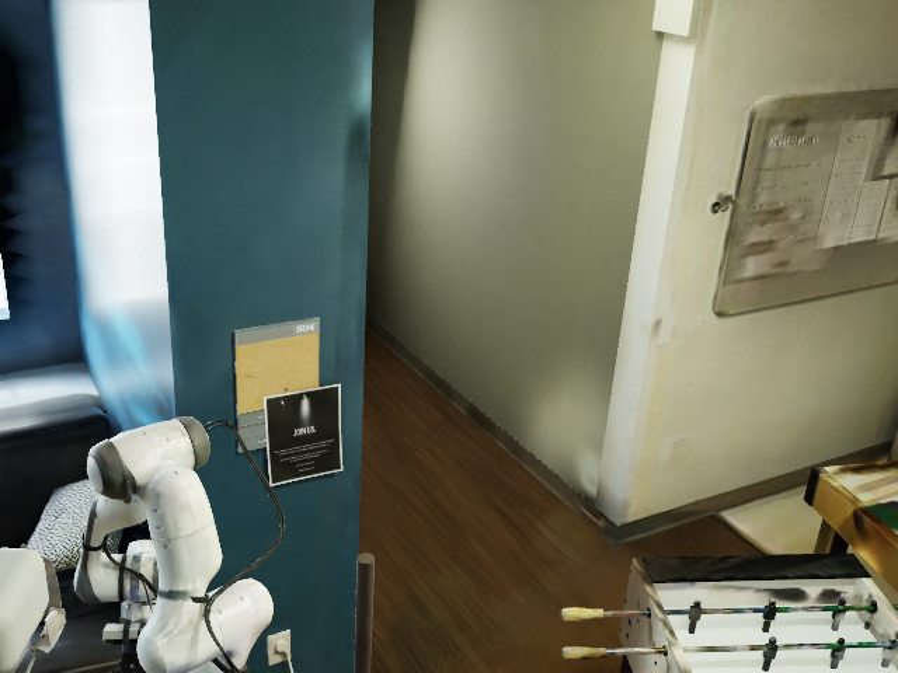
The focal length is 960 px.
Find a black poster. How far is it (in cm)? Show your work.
Position in the image: (292, 428)
Edge pixels: (266, 437), (340, 432)
Size in the image = √((340 - 266)² + (437 - 432)²) = 74 px
Physical size ≈ 21.3 cm
Distance from the camera = focal length · physical size / size in the image = 960 · 21.3 / 74 = 276.3 cm
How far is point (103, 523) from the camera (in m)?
1.851
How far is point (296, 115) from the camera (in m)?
2.302
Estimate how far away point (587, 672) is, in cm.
354.1
